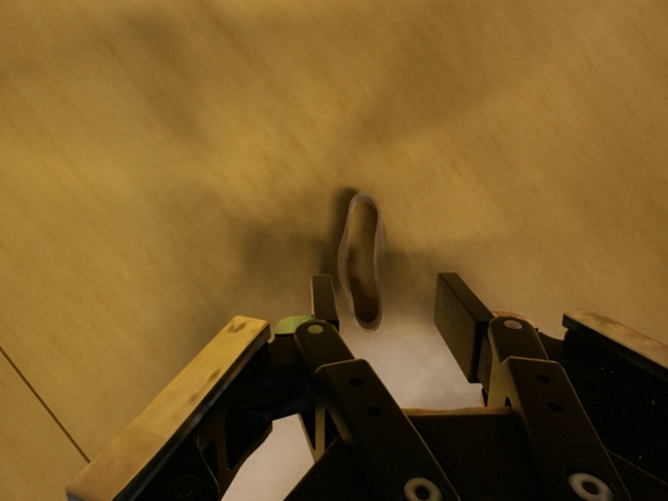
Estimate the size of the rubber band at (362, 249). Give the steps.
Real span ≈ 5.2 cm
Edge pixels: (357, 327), (366, 192)
Span in pixels = √((366 - 357)² + (327 - 192)²) = 135 px
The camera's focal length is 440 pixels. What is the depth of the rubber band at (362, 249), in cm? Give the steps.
Distance = focal length · real span / span in pixels = 440 · 5.2 / 135 = 16.9 cm
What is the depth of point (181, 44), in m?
0.187
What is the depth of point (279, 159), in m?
0.185
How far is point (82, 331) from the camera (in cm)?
18.1
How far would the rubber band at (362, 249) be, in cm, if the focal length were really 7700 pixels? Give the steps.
Distance = focal length · real span / span in pixels = 7700 · 5.2 / 135 = 296.6 cm
